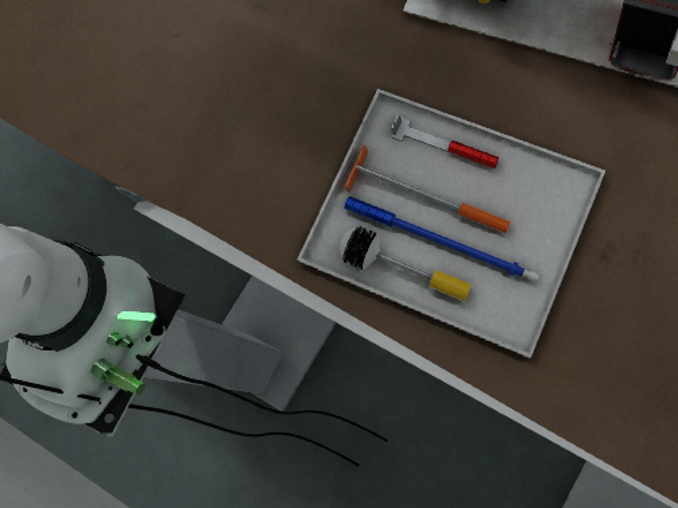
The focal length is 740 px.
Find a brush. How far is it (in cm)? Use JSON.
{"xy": [361, 241], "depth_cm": 84.3}
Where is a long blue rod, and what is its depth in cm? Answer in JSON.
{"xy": [380, 213], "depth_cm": 86.2}
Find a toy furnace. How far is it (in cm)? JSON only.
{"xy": [604, 6], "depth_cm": 91.0}
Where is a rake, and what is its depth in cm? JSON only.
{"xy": [467, 209], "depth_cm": 85.1}
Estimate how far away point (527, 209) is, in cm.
86.1
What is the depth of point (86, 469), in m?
1.608
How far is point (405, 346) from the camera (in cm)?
84.3
